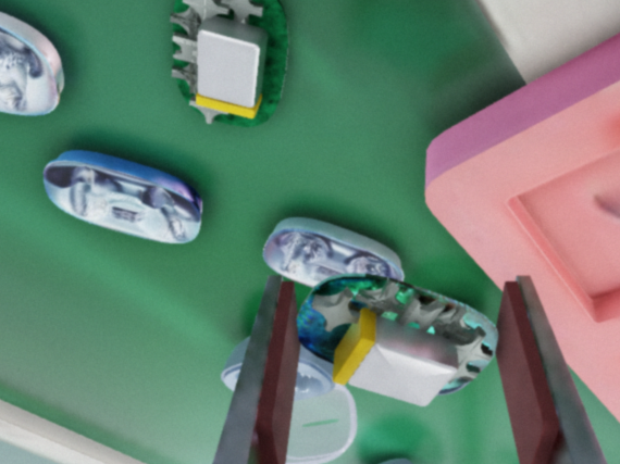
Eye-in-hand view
How far should you strafe to line up with the inner tray near (113, 201)? No need to be exact.
11 cm left

how far ahead along the gripper direction is the inner tray near (113, 201)
No need to be exact.
Approximately 8 cm

